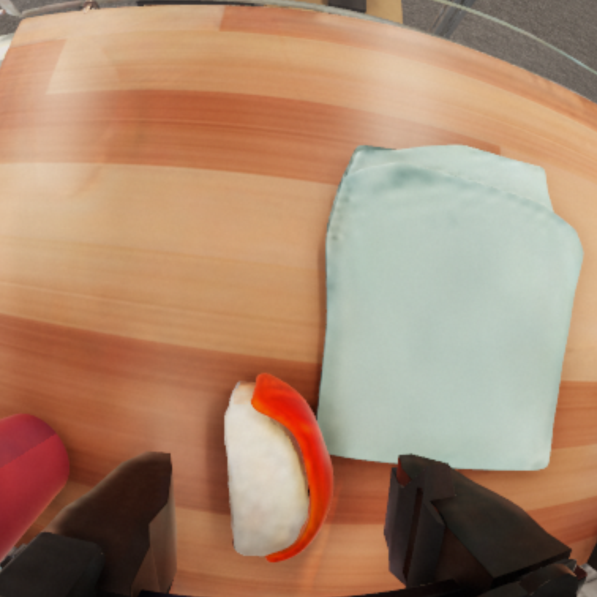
Up/down to aim the gripper at the point at (476,75) (camera frame): up
lateral correction for the mint green folded cloth at (450,259): 2.2 inches to the right
Up/down (gripper camera) from the tool axis to the mint green folded cloth at (450,259): up
the point at (155,417) sideways correction: 1.7 inches to the left
the mint green folded cloth at (450,259) forward distance from tips along the tool axis: 1.2 inches
the point at (476,75) left/right of gripper: right
